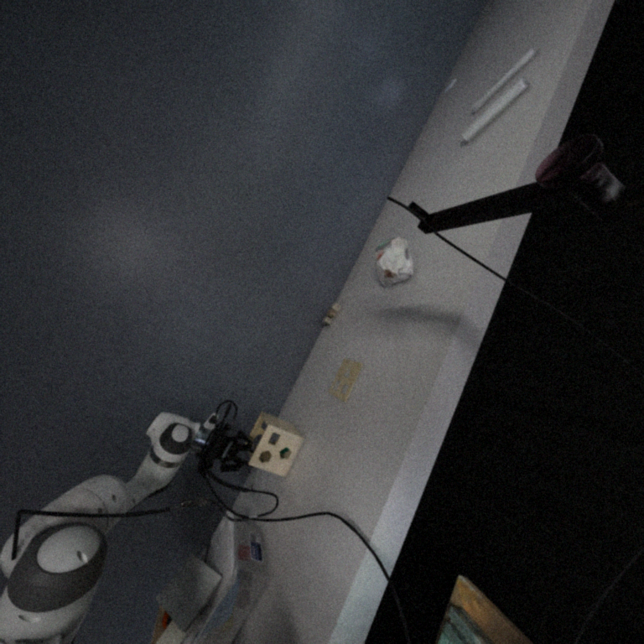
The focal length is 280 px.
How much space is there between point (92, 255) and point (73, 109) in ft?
1.645

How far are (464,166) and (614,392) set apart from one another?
44.51 inches

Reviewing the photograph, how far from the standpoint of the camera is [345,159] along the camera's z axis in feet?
4.499

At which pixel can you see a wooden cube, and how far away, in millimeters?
(287, 431), 950 millimeters

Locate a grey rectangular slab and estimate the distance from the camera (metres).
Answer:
(173, 598), 0.742 metres

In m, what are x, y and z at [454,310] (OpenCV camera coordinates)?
(0.321, -0.028, 0.677)

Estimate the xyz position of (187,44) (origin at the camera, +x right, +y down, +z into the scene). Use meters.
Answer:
(-0.530, -1.095, 1.097)

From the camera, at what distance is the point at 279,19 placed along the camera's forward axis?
1236 millimetres

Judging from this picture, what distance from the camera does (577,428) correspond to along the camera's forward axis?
3.983ft

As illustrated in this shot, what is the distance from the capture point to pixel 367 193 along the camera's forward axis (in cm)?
142.4

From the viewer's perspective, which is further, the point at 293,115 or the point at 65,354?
the point at 293,115

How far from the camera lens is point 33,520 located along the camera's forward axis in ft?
1.514

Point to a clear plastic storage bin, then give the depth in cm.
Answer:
(241, 598), 74.0 cm

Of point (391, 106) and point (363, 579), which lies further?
point (391, 106)

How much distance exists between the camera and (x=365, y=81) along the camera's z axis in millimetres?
1408

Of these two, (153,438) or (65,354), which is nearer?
(153,438)

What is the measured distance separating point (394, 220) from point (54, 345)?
1.390 metres

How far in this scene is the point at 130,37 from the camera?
102.5 cm

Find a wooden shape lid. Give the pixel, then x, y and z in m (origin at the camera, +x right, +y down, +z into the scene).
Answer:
(357, 366), at (0.116, 0.143, 0.908)

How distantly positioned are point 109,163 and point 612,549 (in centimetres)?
225.1

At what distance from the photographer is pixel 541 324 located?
61.39 inches

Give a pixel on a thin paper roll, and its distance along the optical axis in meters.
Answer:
[494,88], 1.036 meters
